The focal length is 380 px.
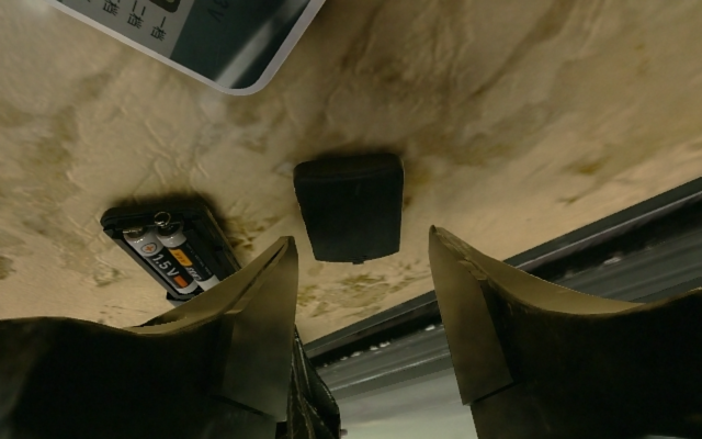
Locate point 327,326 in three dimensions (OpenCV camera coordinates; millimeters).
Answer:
(-16, 70, 252)

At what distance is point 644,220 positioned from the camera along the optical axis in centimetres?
19.4

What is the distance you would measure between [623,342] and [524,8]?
81mm

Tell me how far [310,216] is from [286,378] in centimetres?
5.6

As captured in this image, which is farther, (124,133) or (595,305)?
(124,133)

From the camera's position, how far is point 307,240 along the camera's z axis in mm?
167

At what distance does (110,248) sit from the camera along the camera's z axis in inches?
6.32

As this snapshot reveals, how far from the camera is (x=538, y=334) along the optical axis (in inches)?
2.70

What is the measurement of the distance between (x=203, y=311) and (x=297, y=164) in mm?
62

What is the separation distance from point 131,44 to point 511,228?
15.6 centimetres

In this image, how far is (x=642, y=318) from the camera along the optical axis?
43mm

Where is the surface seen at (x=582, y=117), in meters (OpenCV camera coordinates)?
(0.074, -0.032, 0.122)

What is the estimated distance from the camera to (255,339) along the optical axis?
9.2cm

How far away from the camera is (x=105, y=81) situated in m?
0.099

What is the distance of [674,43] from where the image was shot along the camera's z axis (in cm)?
10.3

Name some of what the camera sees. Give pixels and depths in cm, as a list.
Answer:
- battery (189, 254): 14.4 cm

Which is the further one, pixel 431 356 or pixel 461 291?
pixel 431 356
